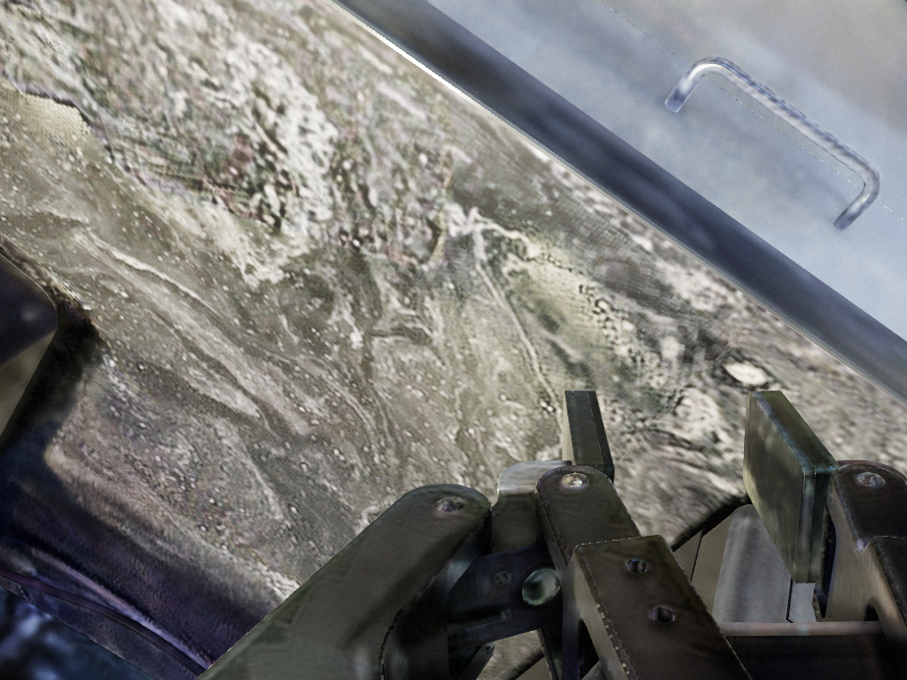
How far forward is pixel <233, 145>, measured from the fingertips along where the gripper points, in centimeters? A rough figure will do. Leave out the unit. 19
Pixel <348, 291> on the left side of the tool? yes
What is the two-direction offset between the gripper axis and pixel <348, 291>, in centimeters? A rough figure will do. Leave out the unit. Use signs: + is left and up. (+11, -2)
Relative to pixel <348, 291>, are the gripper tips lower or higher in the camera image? lower
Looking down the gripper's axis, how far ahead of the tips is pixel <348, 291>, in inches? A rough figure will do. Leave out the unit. 7
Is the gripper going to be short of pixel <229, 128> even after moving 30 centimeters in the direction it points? no
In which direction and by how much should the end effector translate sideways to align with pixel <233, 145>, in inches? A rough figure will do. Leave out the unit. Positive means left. +6
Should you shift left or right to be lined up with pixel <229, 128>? left
